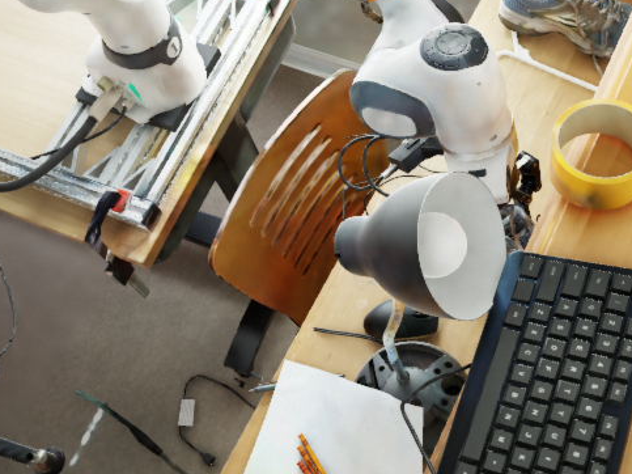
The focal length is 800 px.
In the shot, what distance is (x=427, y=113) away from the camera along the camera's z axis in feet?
2.854

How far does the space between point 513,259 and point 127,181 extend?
793mm

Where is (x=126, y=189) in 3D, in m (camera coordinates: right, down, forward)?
(-0.310, -0.078, 1.317)

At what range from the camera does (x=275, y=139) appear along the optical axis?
50.35 inches

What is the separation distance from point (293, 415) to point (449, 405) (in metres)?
0.231

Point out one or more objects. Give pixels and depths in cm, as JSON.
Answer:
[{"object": "grey blue shoe", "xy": [599, 34], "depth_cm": 124.7}, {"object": "dark grey desk lamp", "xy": [437, 245], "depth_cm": 67.1}, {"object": "yellow tape roll", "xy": [572, 119], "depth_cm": 73.1}]

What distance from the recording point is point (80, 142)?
1344 mm

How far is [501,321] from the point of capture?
68.5 centimetres

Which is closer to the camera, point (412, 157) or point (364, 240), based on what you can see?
point (364, 240)

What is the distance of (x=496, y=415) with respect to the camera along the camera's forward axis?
0.651 m

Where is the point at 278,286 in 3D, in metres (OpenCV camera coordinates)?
(-0.065, 0.085, 1.395)

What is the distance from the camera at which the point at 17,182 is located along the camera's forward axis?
1336 millimetres

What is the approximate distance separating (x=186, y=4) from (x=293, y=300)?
1.943ft

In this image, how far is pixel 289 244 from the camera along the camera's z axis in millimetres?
1393

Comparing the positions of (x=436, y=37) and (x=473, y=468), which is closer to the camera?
(x=473, y=468)

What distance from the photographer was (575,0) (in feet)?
4.013

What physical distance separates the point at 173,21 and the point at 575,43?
25.68 inches

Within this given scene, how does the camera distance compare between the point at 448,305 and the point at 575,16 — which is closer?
the point at 448,305
